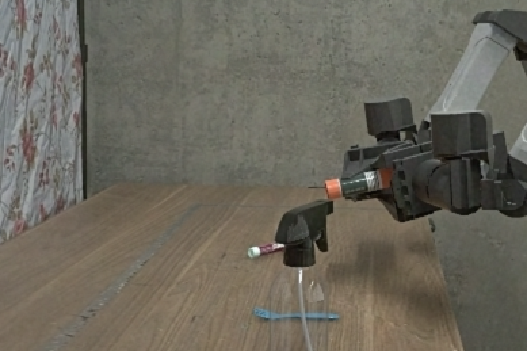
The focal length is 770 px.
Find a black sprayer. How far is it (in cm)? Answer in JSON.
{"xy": [300, 248], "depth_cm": 76.1}
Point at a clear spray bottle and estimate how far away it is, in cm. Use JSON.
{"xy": [297, 297], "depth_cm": 75.4}
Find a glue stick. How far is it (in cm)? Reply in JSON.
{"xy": [338, 190], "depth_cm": 105.0}
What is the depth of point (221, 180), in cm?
185.3
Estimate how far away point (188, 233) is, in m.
1.382
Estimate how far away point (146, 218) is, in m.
1.487
